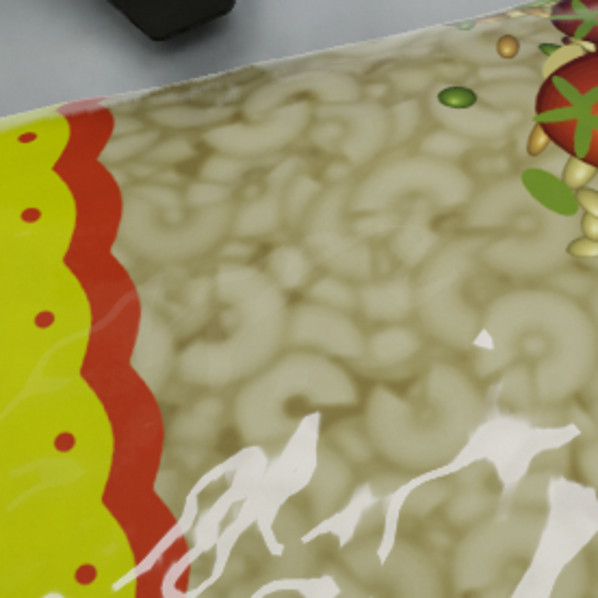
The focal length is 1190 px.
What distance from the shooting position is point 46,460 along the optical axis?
139 millimetres

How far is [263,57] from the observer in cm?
20.4

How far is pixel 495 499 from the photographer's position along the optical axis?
132 millimetres

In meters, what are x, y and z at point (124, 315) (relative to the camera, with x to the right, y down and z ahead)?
(-0.021, 0.002, 0.145)

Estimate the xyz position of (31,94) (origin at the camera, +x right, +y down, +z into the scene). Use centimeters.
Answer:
(-4.4, -3.4, 20.6)

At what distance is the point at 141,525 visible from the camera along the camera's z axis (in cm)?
13.5

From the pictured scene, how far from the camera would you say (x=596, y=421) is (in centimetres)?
13.3

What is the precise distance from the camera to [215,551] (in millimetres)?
134

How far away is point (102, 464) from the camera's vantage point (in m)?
0.138

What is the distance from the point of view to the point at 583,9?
6.66 inches

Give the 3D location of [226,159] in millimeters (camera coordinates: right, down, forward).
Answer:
(-9, -18, 156)

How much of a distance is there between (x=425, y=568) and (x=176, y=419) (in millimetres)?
34

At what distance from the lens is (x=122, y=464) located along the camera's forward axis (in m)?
0.138
